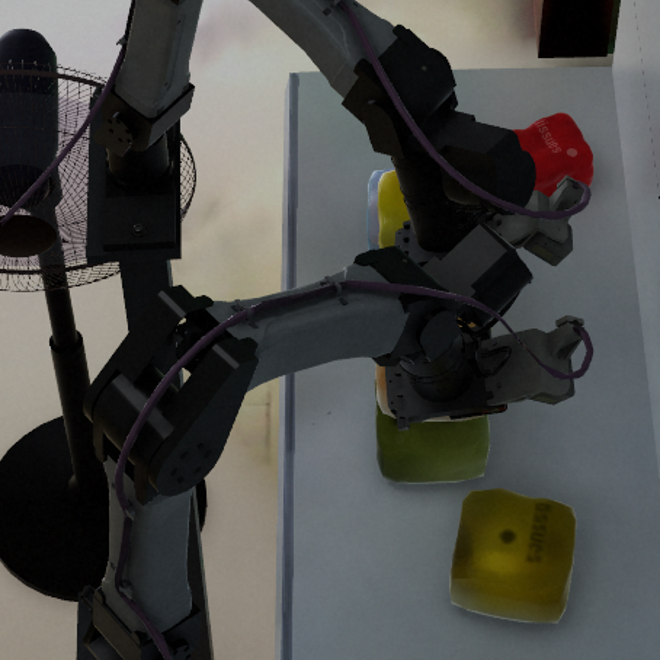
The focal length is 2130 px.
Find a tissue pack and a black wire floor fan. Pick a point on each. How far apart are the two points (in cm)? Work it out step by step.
Tissue pack: at (522, 558), depth: about 185.4 cm
Black wire floor fan: at (58, 556), depth: about 324.5 cm
Gap in the image plane: about 51.8 cm
Depth gap = 324.5 - 185.4 = 139.1 cm
Straight-line distance = sqrt(gap in the image plane^2 + depth gap^2) = sqrt(51.8^2 + 139.1^2) = 148.4 cm
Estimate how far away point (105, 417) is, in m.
1.56
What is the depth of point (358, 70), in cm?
179.3
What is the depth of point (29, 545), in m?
3.26
